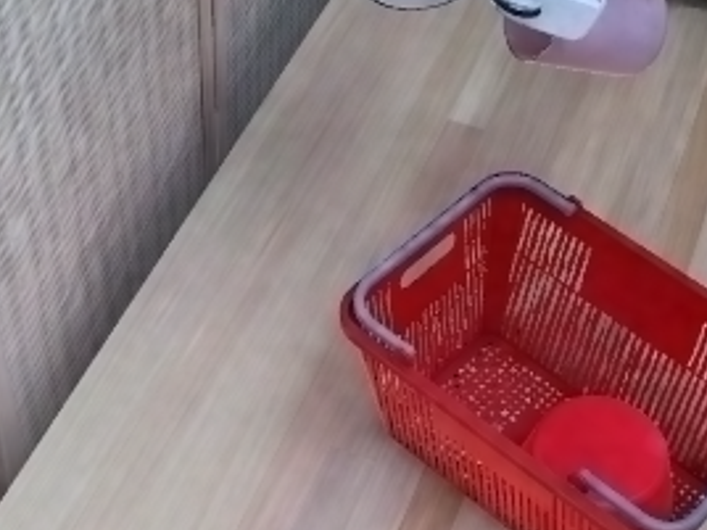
Prompt: What distance separates the red basket at (x=639, y=301) from the surface at (x=505, y=135)?
Response: 0.31 m

Prompt: The red basket at (x=639, y=301) — depth?
Response: 1.09 m

Prompt: Tell me the distance between the camera and the surface at (x=120, y=201).
Response: 1.24 m

